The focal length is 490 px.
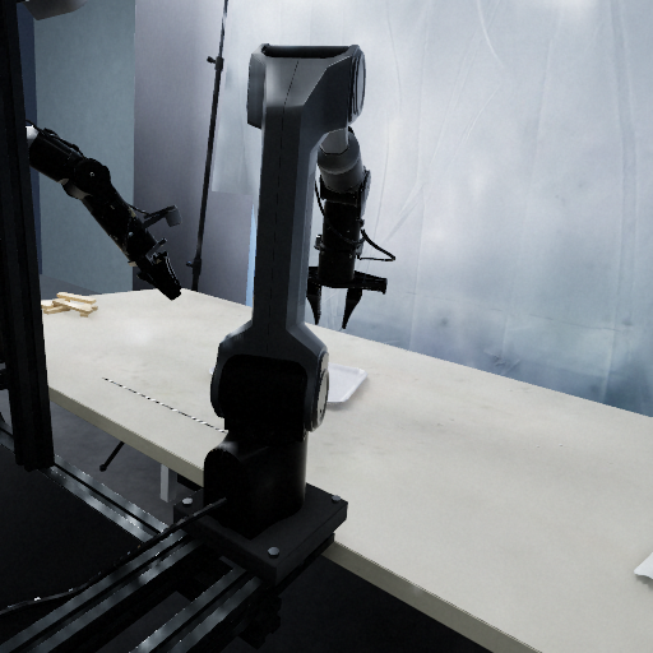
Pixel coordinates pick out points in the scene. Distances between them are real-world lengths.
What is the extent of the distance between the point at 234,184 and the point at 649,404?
52.87 inches

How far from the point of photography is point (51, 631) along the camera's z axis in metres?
0.35

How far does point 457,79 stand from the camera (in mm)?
1153

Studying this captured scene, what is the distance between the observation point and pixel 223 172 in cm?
166.3

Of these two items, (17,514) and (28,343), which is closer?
(17,514)

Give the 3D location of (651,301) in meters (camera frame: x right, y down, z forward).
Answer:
(0.653, -0.050, 0.994)

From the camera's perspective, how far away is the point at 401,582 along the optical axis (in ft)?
1.51

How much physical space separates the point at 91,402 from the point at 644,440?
0.89 meters

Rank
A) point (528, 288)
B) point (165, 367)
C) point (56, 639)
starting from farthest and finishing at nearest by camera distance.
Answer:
point (528, 288) > point (165, 367) > point (56, 639)

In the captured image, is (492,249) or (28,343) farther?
(492,249)

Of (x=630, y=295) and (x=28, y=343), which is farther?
(x=630, y=295)

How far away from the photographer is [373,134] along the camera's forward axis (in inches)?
51.46

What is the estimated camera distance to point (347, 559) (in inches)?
19.34

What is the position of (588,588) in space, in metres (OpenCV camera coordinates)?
(0.249, 0.249, 0.470)

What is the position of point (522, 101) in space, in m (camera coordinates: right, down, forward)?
(0.426, -0.490, 1.075)

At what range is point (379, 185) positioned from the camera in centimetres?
132.1

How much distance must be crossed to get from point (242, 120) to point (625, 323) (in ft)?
4.09

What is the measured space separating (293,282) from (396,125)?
39.09 inches

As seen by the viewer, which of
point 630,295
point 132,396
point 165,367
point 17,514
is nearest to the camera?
point 17,514

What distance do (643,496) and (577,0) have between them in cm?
93.5

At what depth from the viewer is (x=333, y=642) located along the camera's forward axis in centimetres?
124.2

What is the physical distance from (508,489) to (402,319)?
29.80 inches

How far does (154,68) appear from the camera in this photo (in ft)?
6.83
